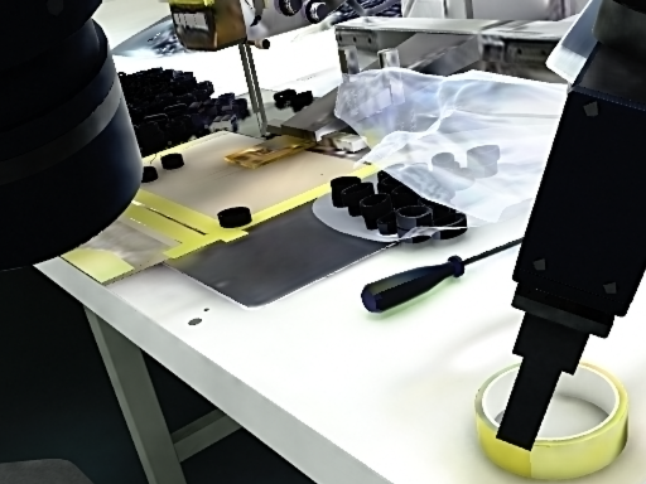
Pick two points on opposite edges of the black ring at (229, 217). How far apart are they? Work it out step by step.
Actual span ≈ 3.4 cm
Edges: (219, 220), (250, 214)
Span in pixels = √((250 − 219)² + (220 − 214)²) = 32 px
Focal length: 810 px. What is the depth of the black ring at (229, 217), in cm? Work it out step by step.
Depth = focal length × actual span ÷ span in pixels = 810 × 3.4 ÷ 32 = 86.1 cm
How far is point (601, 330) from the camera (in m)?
0.298
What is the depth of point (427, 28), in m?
1.229
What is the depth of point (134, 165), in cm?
23.5
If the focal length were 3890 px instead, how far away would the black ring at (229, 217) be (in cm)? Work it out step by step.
Depth = focal length × actual span ÷ span in pixels = 3890 × 3.4 ÷ 32 = 413.3 cm
